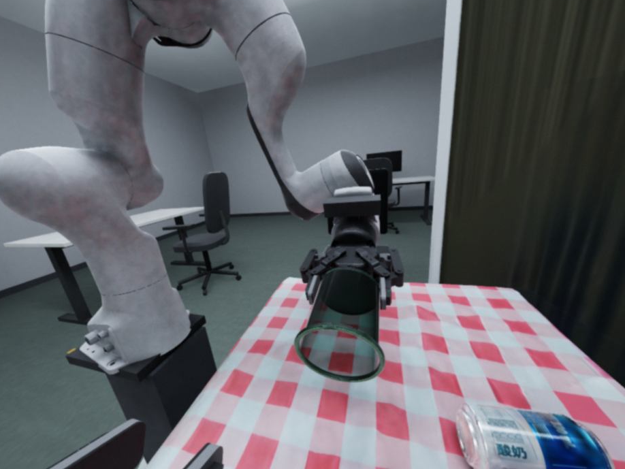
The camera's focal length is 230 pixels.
<question>Am I right that the dark cylindrical container at pixel (350, 357) is closer to the camera than pixel (201, 389), or not?
a. Yes
b. No</question>
<answer>a</answer>
<question>distance camera pixel (330, 230)
a. 175.9cm
b. 305.6cm
c. 530.8cm
d. 101.3cm</question>
<answer>a</answer>
<question>Tell me the distance between the dark cylindrical container at pixel (350, 357) and pixel (506, 419).
a. 11.9cm
b. 17.1cm</question>
<answer>b</answer>
